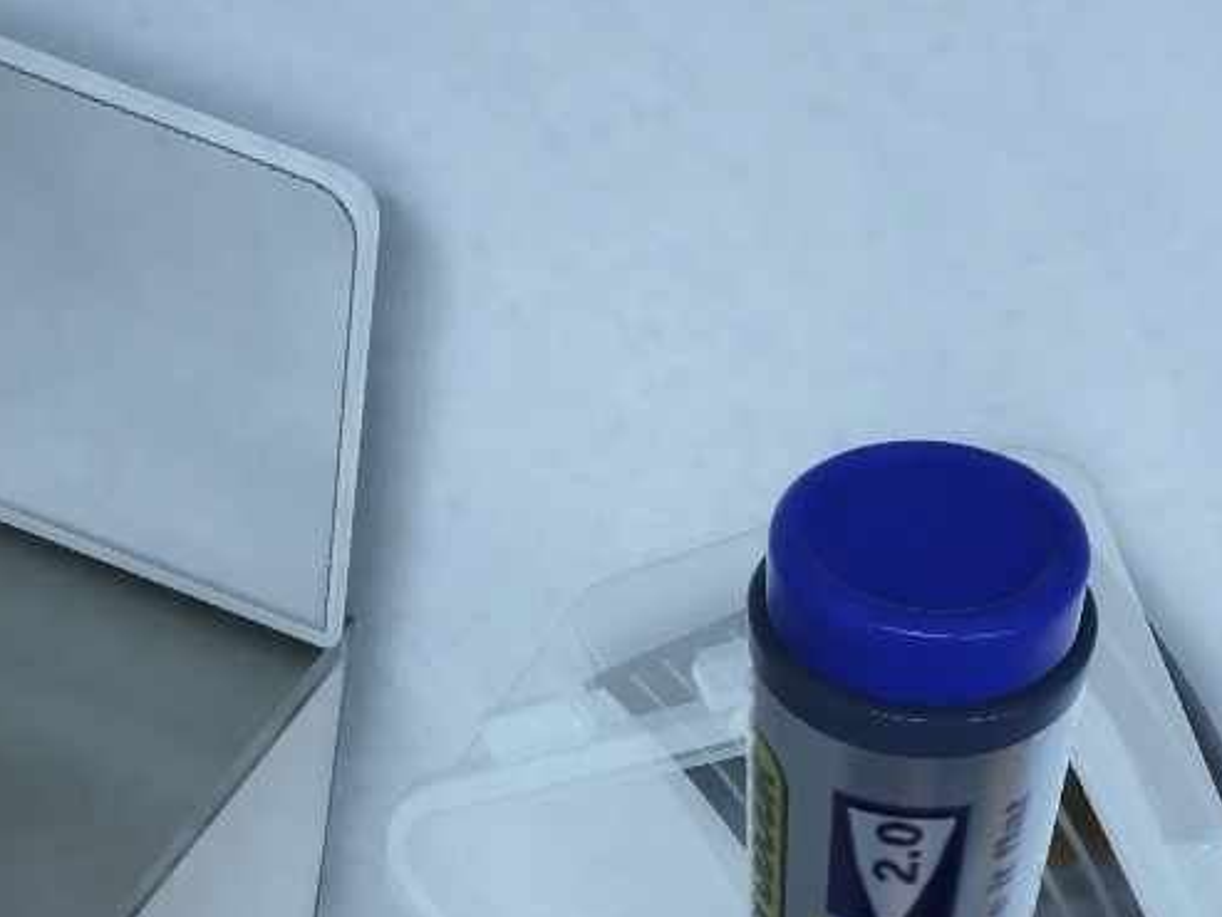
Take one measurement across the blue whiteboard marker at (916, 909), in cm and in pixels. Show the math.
Real size ≈ 1.8 cm
Opposite edges: (746, 909), (1033, 909)
Size in the image = 1033 - 746 = 287 px
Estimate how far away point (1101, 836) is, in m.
0.283
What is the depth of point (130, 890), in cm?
23.5
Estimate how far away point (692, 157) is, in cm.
22.6
